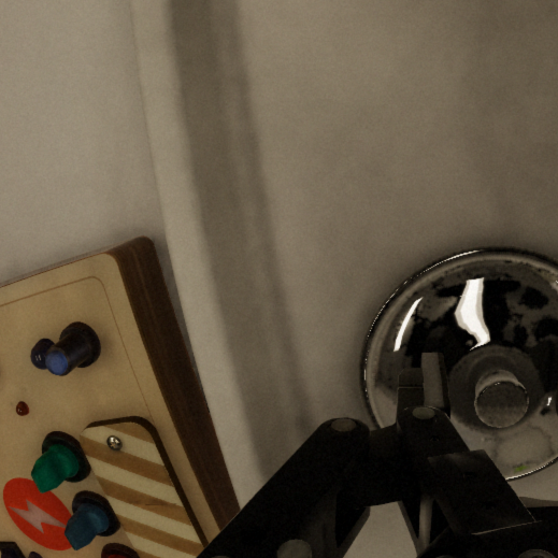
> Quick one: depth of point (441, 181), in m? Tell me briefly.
0.159 m or so.
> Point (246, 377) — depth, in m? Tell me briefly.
Roughly 0.169 m.
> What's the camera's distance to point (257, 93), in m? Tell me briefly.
That's 0.164 m.
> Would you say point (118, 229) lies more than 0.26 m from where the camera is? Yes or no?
no
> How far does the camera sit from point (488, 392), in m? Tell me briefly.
0.149 m.
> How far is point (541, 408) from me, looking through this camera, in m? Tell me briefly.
Close to 0.157 m.
